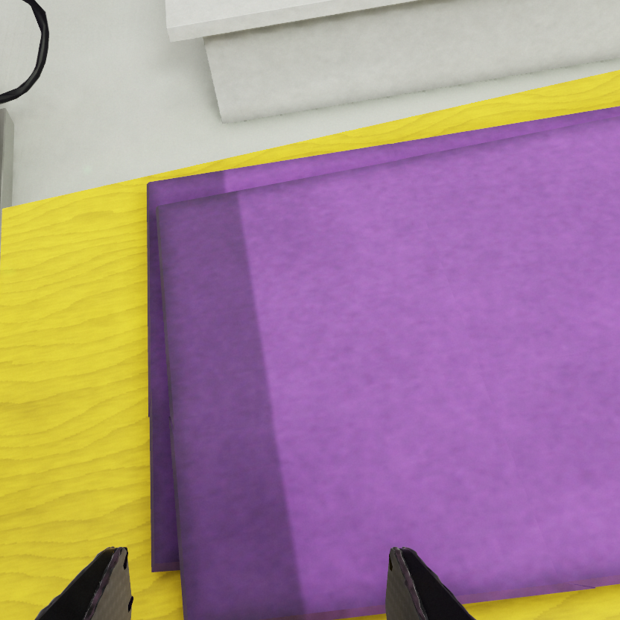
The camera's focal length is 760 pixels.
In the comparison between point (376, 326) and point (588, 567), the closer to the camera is point (588, 567).
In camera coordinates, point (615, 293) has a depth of 8 in.
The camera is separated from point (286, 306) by 8 in.
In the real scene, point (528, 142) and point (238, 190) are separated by 3 in, point to point.
